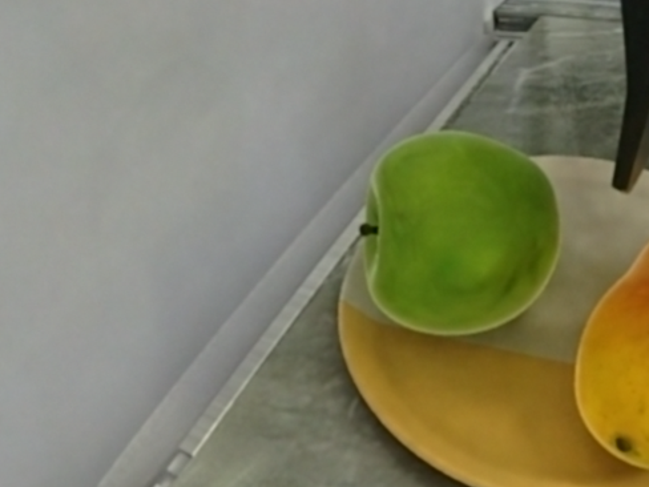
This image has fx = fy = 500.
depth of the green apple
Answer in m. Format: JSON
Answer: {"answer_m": 0.157}
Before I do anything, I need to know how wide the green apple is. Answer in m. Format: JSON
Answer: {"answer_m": 0.074}
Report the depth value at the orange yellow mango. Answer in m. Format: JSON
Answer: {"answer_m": 0.121}
